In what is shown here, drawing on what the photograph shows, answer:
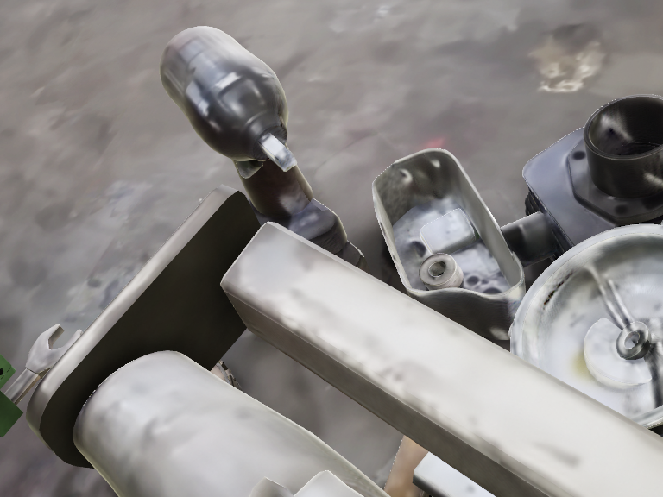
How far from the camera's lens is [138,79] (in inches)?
46.24

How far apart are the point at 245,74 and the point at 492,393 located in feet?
1.466

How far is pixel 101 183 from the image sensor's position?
1.068 metres

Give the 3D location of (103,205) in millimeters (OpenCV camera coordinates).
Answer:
(-252, -47, 1043)

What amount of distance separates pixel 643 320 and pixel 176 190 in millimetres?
551

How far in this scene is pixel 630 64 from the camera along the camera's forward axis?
3.059ft

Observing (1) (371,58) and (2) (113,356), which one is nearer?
(2) (113,356)

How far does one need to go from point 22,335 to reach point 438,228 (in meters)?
0.435

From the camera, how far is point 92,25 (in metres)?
1.290

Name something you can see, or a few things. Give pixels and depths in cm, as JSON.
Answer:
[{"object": "round silver flywheel cover", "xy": [625, 281], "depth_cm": 65.3}, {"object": "steel spacer", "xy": [430, 275], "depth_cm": 80.5}]

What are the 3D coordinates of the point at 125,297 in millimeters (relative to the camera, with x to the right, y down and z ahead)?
(-67, 16, 308)

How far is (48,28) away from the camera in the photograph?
1.322 metres

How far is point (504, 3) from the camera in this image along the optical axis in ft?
3.447

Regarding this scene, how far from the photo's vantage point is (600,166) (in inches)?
27.88

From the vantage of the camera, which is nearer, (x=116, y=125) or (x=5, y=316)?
(x=5, y=316)

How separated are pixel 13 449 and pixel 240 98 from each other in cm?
42.3

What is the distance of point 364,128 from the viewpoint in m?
0.991
